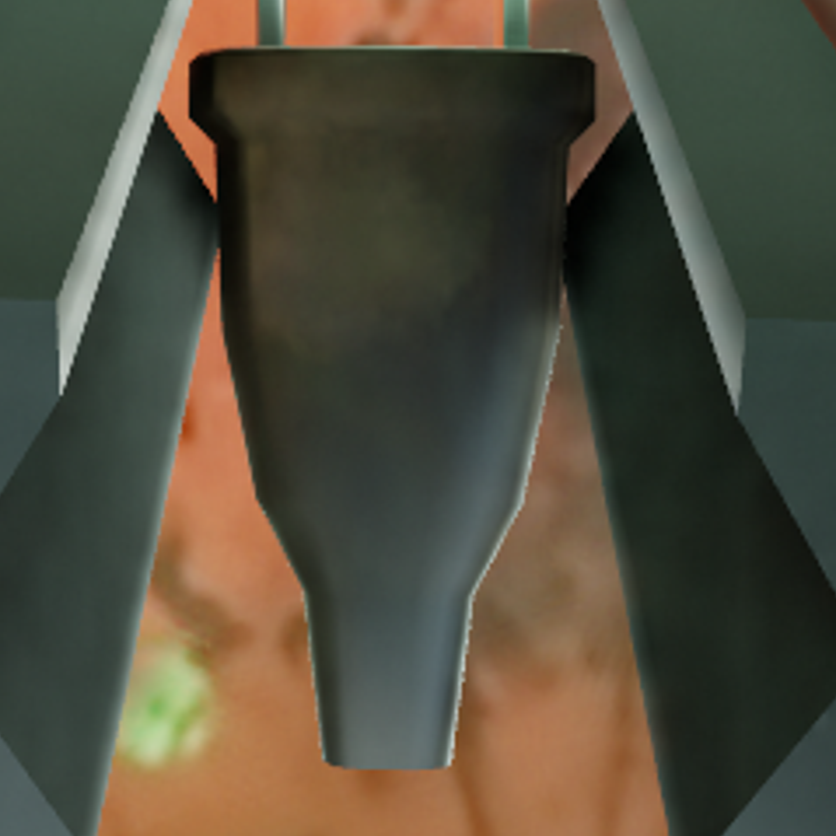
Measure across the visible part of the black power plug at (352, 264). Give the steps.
Physical size ≈ 1.8 cm
Edge pixels: (220, 264), (562, 264)
Size in the image = 562 - 220 = 342 px
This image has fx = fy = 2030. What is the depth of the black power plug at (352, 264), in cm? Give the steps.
Distance = focal length × physical size / size in the image = 2030 × 1.8 / 342 = 10.7 cm
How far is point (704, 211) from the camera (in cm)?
6.3
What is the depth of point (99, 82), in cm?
7.5
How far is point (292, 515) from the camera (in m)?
0.106
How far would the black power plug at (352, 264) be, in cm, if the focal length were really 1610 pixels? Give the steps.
Distance = focal length × physical size / size in the image = 1610 × 1.8 / 342 = 8.5 cm
